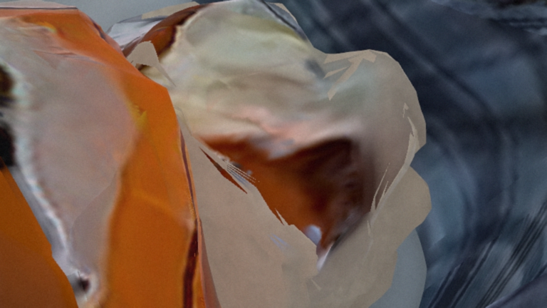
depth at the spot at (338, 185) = 20.5 inches
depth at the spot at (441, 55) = 21.7 inches
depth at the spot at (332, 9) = 22.4 inches
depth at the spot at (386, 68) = 21.2 inches
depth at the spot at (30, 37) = 18.6 inches
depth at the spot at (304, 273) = 20.3 inches
